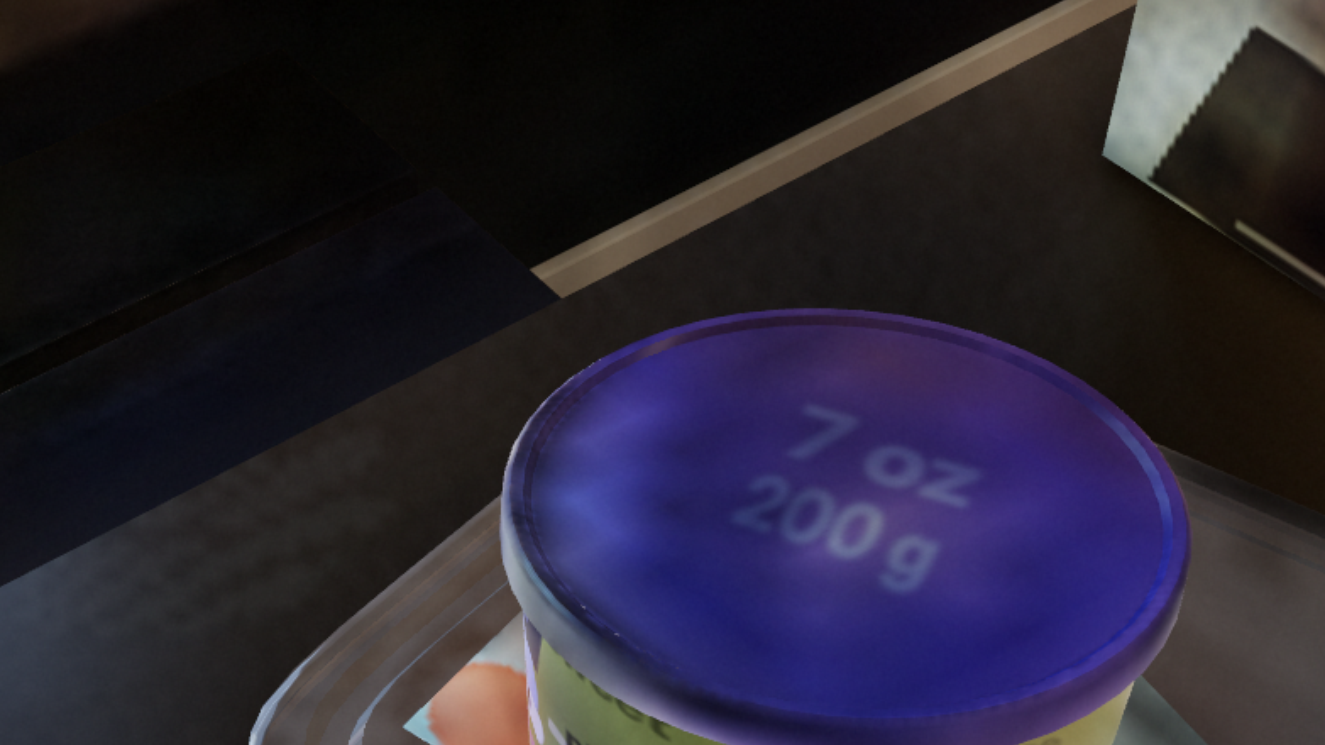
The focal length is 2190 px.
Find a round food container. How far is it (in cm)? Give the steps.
Pixel: (989, 586)
Edges: (502, 493), (1185, 579)
Span in the image = sqrt((1185 - 502)^2 + (579 - 493)^2) = 688 px
Real span: about 9.4 cm
Depth = focal length * real span / span in the image = 2190 * 9.4 / 688 = 29.9 cm
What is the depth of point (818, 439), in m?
0.32
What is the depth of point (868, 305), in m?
0.52
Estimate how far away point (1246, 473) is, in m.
0.49
